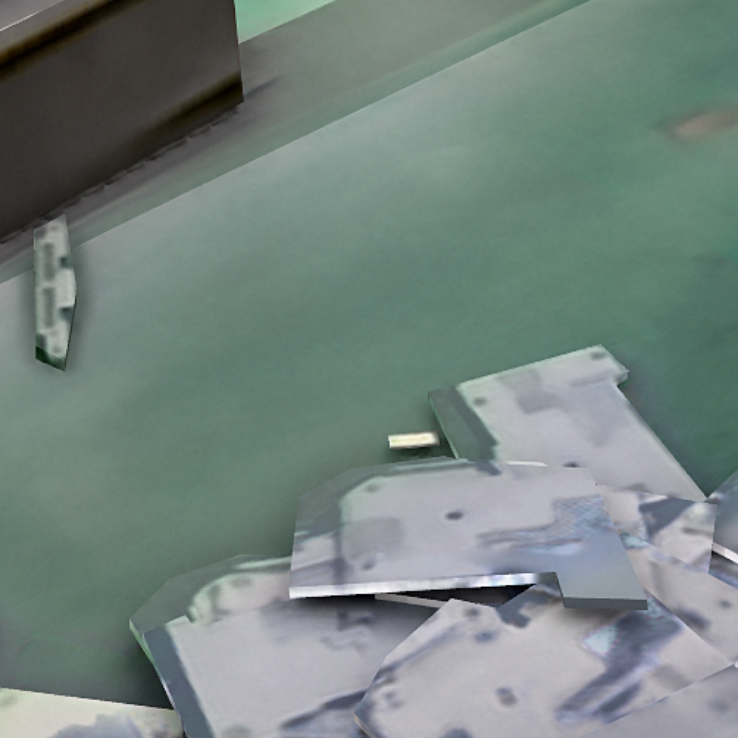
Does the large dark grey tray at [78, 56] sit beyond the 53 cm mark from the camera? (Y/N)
N

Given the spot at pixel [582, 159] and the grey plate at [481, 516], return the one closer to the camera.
The grey plate at [481, 516]

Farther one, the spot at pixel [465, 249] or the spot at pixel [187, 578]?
The spot at pixel [465, 249]

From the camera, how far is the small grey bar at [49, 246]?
41.3 cm

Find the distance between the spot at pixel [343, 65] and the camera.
48.2 cm

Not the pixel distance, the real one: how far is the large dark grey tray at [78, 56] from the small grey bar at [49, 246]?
4.1 cm

